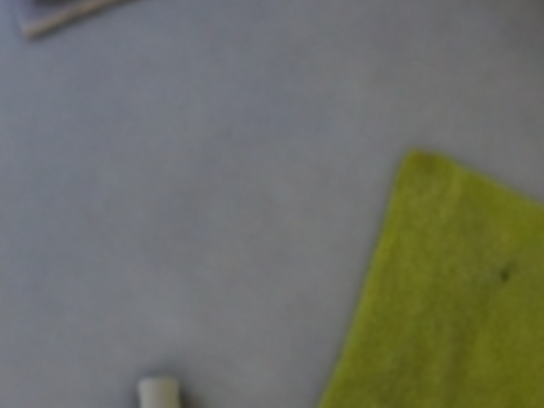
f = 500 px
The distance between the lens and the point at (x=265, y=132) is 304 millimetres.
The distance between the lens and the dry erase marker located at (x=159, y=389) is 211 millimetres.
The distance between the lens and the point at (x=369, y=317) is 248 millimetres.
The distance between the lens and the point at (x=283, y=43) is 344 millimetres.
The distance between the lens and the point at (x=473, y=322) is 249 millimetres.
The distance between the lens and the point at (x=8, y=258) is 258 millimetres.
